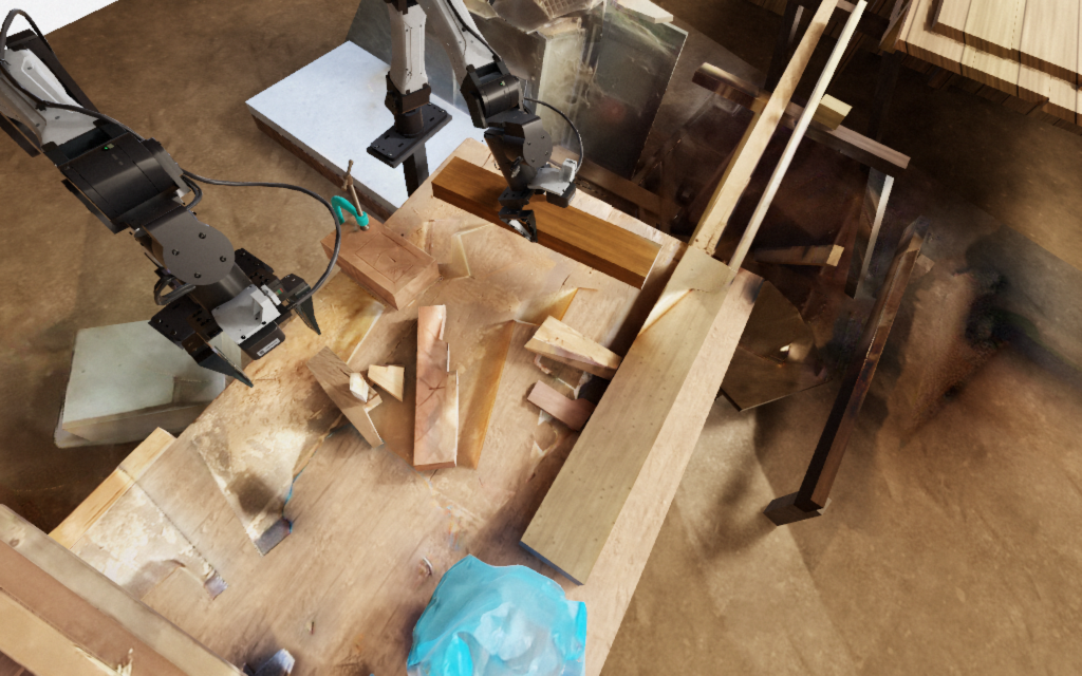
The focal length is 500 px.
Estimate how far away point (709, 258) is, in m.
1.018
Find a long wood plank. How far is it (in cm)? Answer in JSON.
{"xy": [694, 284], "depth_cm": 98.4}
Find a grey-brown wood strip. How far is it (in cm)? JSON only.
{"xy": [339, 389], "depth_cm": 84.8}
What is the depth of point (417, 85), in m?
1.018
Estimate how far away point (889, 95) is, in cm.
193.3
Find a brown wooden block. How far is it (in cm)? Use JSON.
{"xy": [399, 263], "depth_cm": 94.9}
